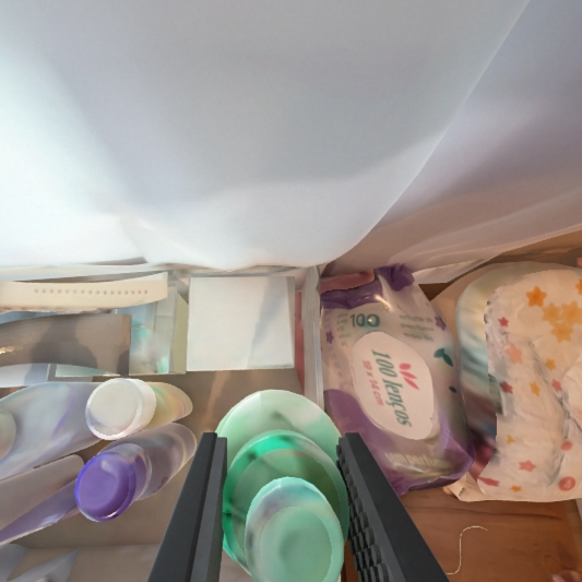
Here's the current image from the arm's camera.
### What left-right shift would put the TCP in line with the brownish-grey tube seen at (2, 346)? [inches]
7.8 in left, roughly.

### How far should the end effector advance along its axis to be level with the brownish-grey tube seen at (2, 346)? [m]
Approximately 0.158 m.

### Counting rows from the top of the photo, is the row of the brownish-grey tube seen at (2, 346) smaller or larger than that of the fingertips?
The row number is smaller for the brownish-grey tube seen at (2, 346).

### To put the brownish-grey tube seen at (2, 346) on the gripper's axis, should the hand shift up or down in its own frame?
It's down in the gripper's frame.

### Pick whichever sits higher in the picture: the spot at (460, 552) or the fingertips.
In the picture, the fingertips appear higher than the spot at (460, 552).

